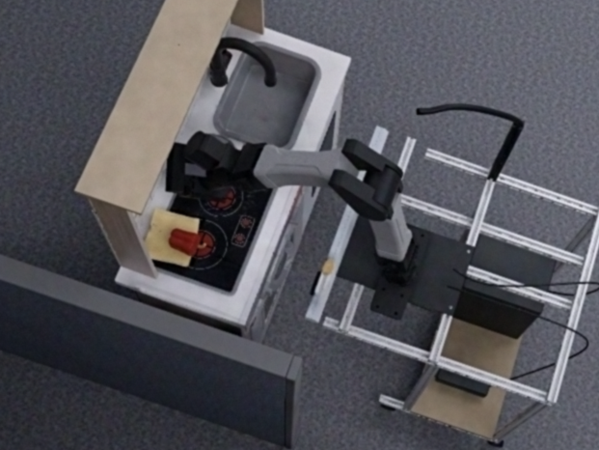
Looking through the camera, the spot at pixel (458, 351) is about 255 cm away.
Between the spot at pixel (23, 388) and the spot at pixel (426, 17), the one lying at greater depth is the spot at pixel (426, 17).
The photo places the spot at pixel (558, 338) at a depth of 266 cm.
